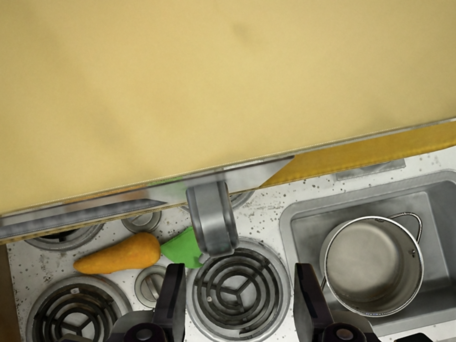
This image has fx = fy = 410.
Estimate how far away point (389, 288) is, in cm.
58.8
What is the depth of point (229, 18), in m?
0.124
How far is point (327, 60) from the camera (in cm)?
12.2
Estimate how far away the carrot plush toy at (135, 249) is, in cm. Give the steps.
Real size ≈ 4.3 cm
Edges: (134, 234), (138, 269)
Size in the image = √((138 - 134)² + (269 - 234)²) = 35 px
Depth = focal length · real size / size in the image = 410 · 4.3 / 35 = 50.4 cm
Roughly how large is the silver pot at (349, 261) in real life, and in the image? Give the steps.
Real size ≈ 13.2 cm
Edges: (320, 267), (423, 263)
Size in the image = √((423 - 320)² + (267 - 263)²) = 103 px
